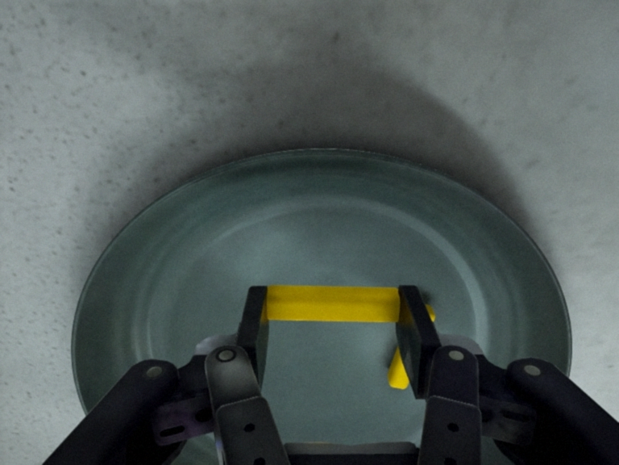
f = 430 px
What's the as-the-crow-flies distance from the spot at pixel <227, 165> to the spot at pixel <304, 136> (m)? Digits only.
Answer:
0.048
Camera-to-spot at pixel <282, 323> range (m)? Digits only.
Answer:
0.243
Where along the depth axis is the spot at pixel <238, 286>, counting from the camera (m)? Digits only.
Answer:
0.234
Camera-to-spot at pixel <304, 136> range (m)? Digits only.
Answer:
0.206
